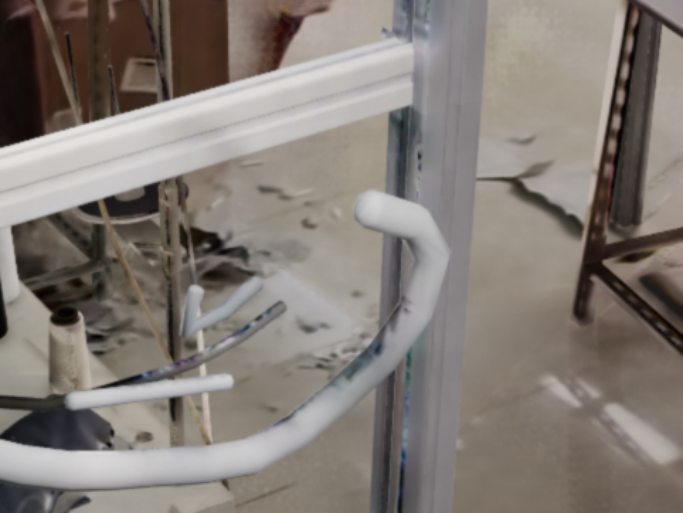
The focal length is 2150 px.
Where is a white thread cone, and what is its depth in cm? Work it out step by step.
Pixel: (64, 362)
Edge pixels: (48, 350), (87, 350)
Span in pixels = 87 - 48 = 39 px
Real span: about 4.4 cm
Depth = focal length * real span / span in pixels = 2150 * 4.4 / 39 = 242.6 cm
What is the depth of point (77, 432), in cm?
233.6
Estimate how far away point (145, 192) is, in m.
2.267
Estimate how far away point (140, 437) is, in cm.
240.2
